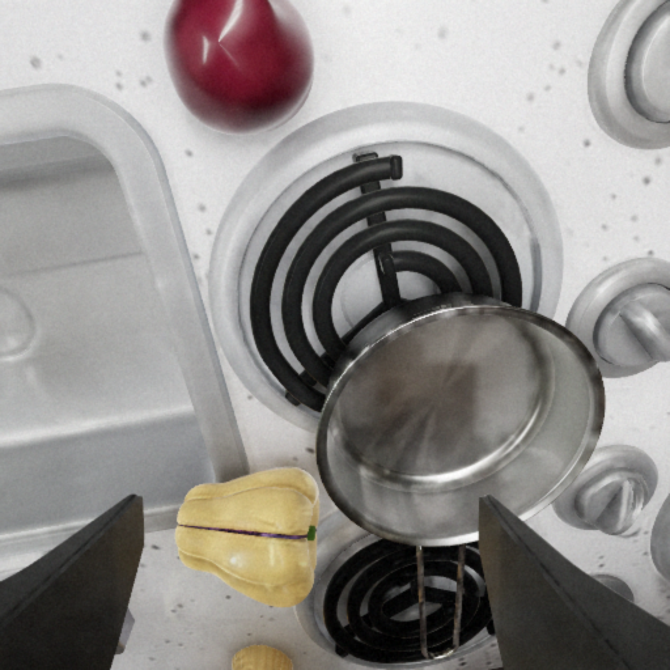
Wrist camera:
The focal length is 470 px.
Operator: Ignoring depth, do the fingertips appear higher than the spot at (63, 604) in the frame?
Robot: Yes.
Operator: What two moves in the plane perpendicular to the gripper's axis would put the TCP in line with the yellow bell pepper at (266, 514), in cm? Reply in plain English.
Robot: To line the gripper up with the yellow bell pepper at (266, 514) in its own frame, it should move 2.0 cm left and 3.2 cm down.
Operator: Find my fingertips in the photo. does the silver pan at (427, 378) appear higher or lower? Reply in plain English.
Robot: The silver pan at (427, 378) is higher in the photo.
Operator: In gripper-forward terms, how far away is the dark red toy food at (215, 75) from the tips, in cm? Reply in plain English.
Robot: Along the tool axis, the dark red toy food at (215, 75) sits beyond the tool tip by 1.8 cm.
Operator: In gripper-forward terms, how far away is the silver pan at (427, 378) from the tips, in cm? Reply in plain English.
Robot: Along the tool axis, the silver pan at (427, 378) sits beyond the tool tip by 7.6 cm.
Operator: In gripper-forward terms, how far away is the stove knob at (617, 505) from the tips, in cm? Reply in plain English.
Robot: Along the tool axis, the stove knob at (617, 505) sits beyond the tool tip by 11.6 cm.
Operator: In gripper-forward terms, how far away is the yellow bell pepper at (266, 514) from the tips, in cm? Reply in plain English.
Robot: Along the tool axis, the yellow bell pepper at (266, 514) sits beyond the tool tip by 6.6 cm.
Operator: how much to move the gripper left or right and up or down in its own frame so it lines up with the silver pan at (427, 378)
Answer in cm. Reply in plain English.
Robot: The sideways and vertical offset from the gripper's axis to the silver pan at (427, 378) is 4.0 cm right and 1.7 cm up.
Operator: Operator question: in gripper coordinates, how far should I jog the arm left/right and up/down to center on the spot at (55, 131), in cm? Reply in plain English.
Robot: The alignment correction needed for the spot at (55, 131) in the gripper frame is 8.2 cm left and 10.0 cm up.
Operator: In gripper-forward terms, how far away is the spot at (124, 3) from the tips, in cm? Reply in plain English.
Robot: Along the tool axis, the spot at (124, 3) sits beyond the tool tip by 4.6 cm.
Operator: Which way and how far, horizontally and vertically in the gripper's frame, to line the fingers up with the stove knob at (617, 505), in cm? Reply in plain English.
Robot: To line the gripper up with the stove knob at (617, 505) in its own frame, it should move 13.9 cm right and 5.2 cm down.
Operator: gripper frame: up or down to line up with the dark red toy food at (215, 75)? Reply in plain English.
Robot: To aim directly at the dark red toy food at (215, 75), the end effector must shift, in its own frame, up.
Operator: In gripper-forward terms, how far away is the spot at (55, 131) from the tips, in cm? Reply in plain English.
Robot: Along the tool axis, the spot at (55, 131) sits beyond the tool tip by 5.2 cm.
